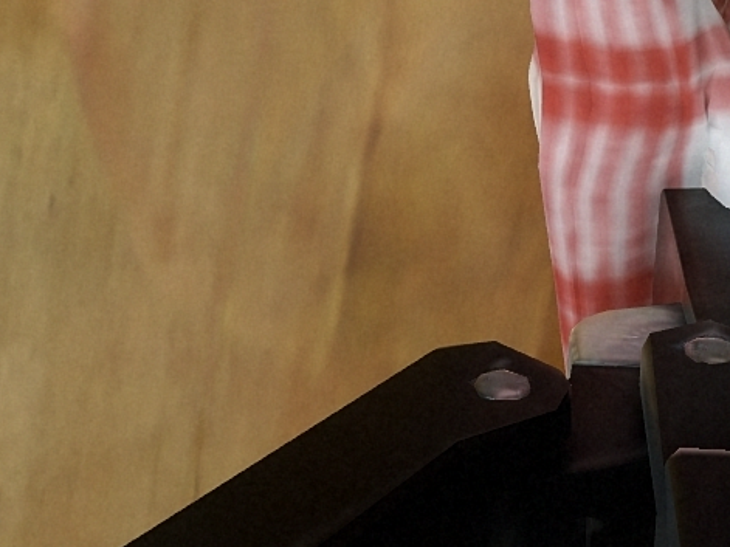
Work out how far the surface at column 340, row 527 is from the camera's viewpoint. -> About 10.1 centimeters from the camera.
The surface at column 577, row 5: more than 7 centimeters from the lens or not? (yes/no) -> yes
Depth to the surface at column 687, row 65, please. -> Somewhere near 15.7 centimeters.
What's the camera's distance to the surface at column 631, row 337? -> That's 13.6 centimeters.
Tell me the distance from the viewpoint to the surface at column 447, row 409. -> 11.5 centimeters, roughly.
the depth at the surface at column 298, row 515? -> Roughly 10.3 centimeters.
Let me know the depth of the surface at column 678, row 275. -> I'd estimate 14.7 centimeters.
I need the actual distance from the surface at column 631, row 337 to the surface at column 577, row 5, not the on-screen one. -> Around 4.1 centimeters, point to point.
